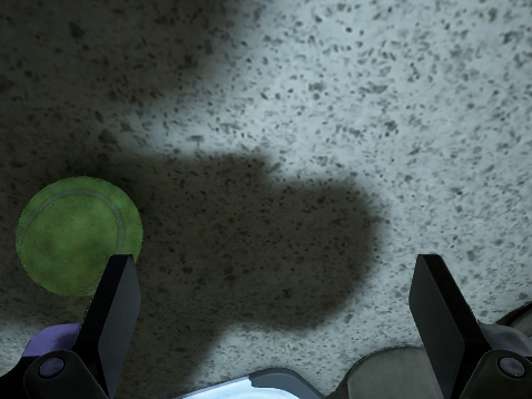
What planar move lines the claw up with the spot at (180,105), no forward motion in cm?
4.6 cm to the left and 1.1 cm up

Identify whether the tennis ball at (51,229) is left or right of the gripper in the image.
Left

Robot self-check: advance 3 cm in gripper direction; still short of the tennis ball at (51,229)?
Yes

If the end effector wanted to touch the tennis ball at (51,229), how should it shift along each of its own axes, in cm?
10.6 cm to the left, 3.4 cm down and 6.2 cm forward

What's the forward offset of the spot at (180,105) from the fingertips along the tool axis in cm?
11.2 cm

